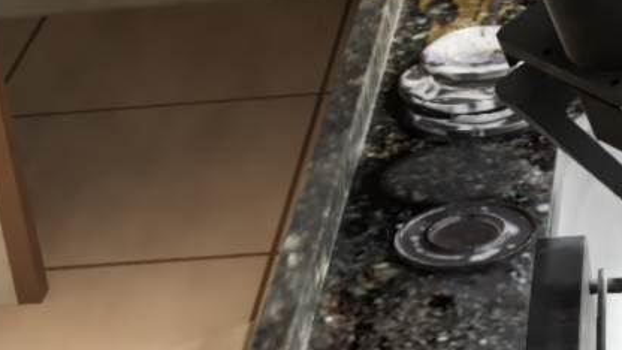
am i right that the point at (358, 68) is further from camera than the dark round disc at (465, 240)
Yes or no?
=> Yes.
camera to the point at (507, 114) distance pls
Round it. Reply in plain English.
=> Approximately 1.3 metres.
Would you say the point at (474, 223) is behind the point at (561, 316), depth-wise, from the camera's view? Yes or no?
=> Yes.
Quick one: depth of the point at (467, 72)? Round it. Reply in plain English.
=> 1.4 metres.
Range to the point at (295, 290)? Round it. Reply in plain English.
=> I'd estimate 1.2 metres.
